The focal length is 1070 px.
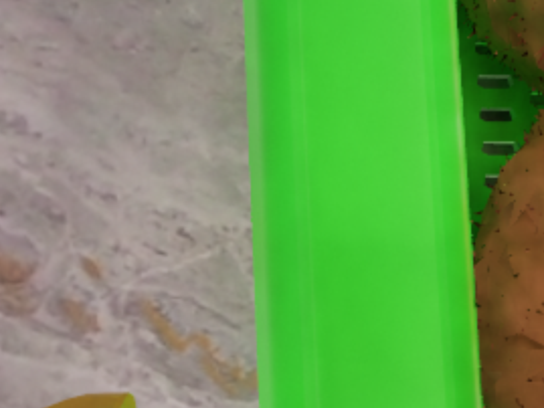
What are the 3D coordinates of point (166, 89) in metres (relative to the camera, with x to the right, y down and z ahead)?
(-0.021, -0.023, 0.222)

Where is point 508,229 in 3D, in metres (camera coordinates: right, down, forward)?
(0.039, 0.004, 0.173)

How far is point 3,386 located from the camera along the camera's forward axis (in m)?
0.208

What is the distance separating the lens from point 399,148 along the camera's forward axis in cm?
12.3

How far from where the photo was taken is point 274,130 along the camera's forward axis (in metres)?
0.123

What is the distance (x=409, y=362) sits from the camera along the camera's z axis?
0.119m

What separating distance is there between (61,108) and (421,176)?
0.373 feet

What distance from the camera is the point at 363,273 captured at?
0.392 feet

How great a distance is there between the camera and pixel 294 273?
0.119 metres

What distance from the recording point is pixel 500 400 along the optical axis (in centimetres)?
17.0

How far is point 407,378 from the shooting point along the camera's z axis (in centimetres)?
11.8

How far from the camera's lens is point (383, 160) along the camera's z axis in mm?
122

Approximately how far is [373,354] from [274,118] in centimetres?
2.9

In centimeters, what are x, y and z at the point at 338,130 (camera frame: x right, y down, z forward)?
(0.8, -0.8, 12.2)
